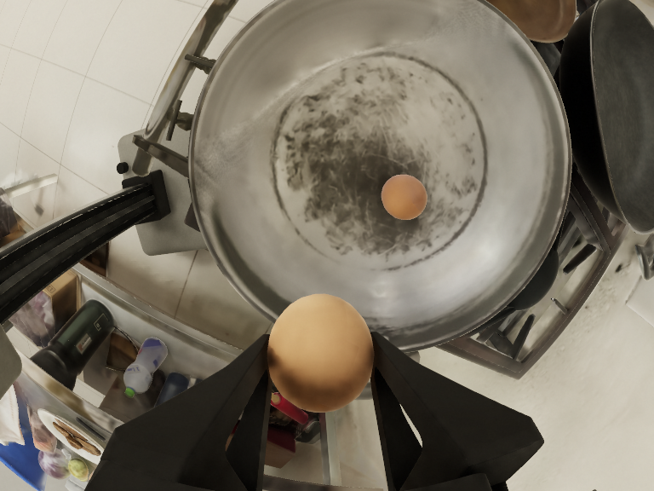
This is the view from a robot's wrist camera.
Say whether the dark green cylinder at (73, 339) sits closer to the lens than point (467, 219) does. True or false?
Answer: false
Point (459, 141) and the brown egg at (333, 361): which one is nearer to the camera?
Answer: brown egg at (333, 361)
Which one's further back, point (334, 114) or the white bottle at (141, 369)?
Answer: white bottle at (141, 369)
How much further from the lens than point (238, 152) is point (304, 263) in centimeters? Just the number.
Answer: 6.5
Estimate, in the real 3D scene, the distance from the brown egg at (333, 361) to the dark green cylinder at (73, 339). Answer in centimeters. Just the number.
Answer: 95.9
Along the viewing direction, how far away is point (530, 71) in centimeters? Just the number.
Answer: 16.9
